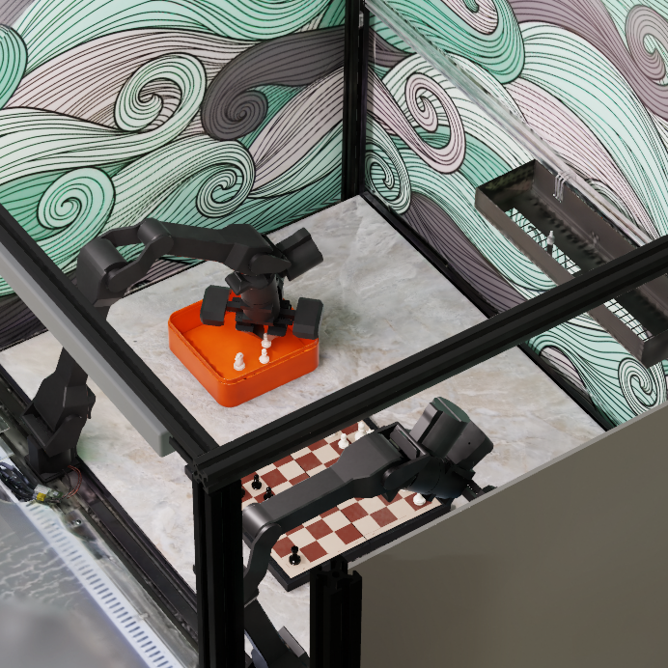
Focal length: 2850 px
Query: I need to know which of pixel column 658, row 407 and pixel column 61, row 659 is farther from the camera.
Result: pixel column 61, row 659
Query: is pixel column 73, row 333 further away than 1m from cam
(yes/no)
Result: yes
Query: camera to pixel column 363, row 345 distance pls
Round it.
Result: 4.5m
